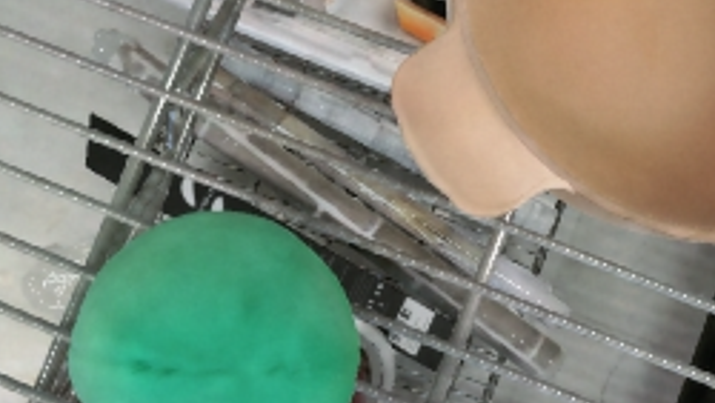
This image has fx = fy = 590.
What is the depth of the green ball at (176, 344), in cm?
13.2
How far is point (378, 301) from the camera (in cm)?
64.0
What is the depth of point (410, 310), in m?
0.639
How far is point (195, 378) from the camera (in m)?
0.120
